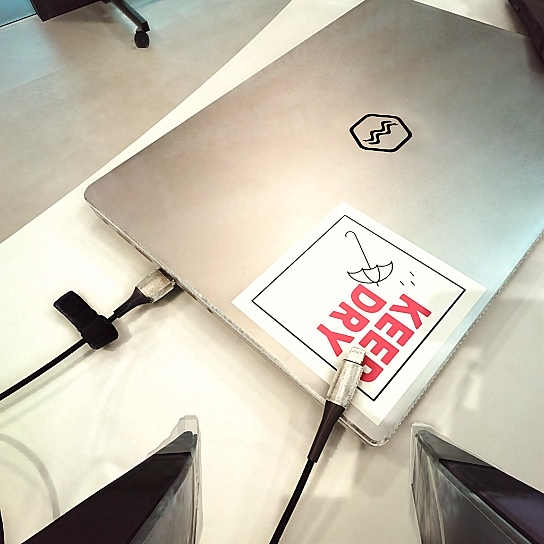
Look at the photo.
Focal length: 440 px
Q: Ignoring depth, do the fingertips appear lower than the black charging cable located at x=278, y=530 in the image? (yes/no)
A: No
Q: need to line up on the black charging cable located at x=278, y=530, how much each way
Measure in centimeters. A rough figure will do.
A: Left: 0 centimeters, then down: 8 centimeters
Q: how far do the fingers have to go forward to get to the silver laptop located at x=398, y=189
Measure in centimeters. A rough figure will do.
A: 19 centimeters
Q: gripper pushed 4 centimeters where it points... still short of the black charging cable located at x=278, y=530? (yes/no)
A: Yes
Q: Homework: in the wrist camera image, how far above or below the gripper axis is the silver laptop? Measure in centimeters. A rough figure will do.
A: Up: 5 centimeters
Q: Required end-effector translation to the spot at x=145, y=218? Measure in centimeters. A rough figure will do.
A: Left: 8 centimeters, then up: 3 centimeters, then forward: 19 centimeters
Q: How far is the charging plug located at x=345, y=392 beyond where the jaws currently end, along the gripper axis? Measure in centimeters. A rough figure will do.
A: 10 centimeters
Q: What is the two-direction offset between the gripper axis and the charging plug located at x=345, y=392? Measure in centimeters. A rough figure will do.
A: Right: 3 centimeters, then down: 4 centimeters
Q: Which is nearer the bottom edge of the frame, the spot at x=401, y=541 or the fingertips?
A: The spot at x=401, y=541
